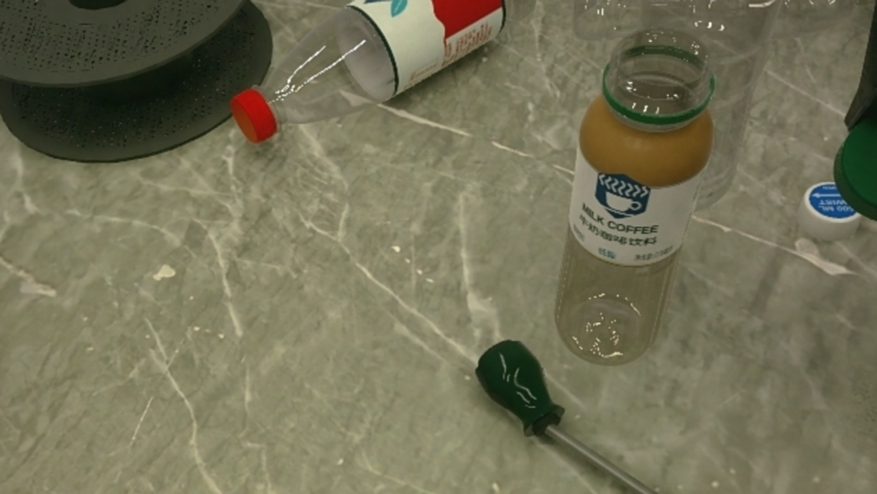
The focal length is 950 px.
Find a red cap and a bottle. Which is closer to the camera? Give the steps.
Red cap: pixel (242, 112), depth ≈ 56.8 cm
Bottle: pixel (635, 189), depth ≈ 37.1 cm
Depths: 37.1 < 56.8
Answer: bottle
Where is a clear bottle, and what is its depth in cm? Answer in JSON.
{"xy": [394, 35], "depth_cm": 57.5}
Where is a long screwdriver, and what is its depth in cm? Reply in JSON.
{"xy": [509, 362], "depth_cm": 45.0}
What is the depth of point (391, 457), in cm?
46.1
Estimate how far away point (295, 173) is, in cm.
59.1
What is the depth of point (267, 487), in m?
0.459
